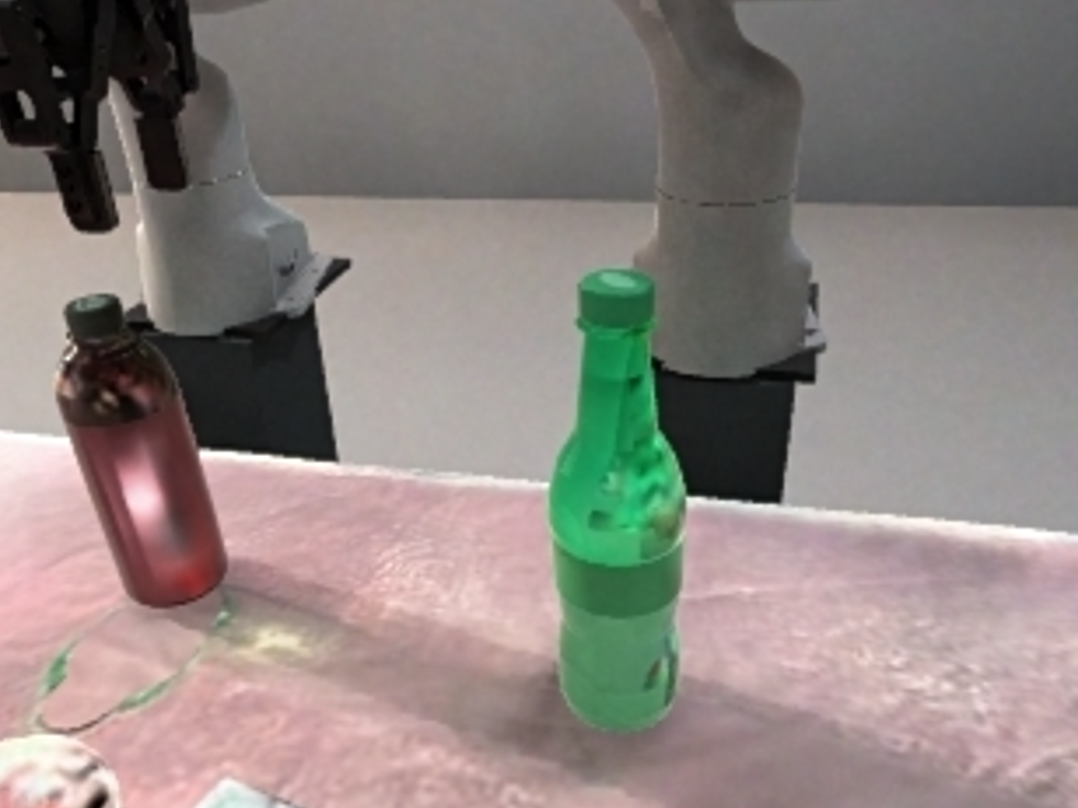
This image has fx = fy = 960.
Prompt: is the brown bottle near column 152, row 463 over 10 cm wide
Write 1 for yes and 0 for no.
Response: 0

